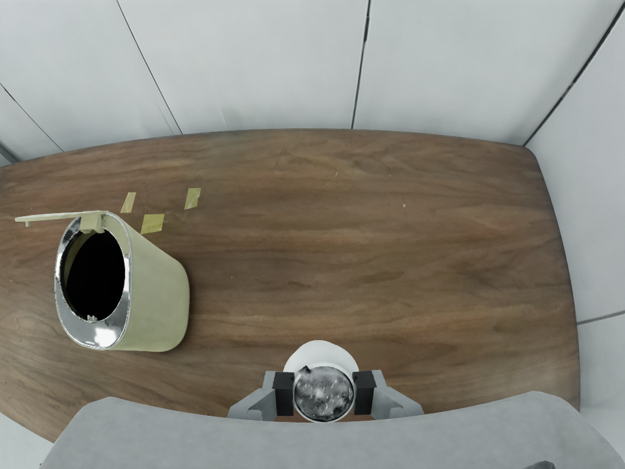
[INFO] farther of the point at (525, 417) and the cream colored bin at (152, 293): The cream colored bin at (152, 293)
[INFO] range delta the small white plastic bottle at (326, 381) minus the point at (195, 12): -22.9 centimetres
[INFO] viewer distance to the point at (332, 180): 47.2 centimetres
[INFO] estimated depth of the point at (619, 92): 25.5 centimetres
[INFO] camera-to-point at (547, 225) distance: 44.3 centimetres
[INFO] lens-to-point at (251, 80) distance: 50.4 centimetres
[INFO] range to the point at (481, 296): 40.0 centimetres
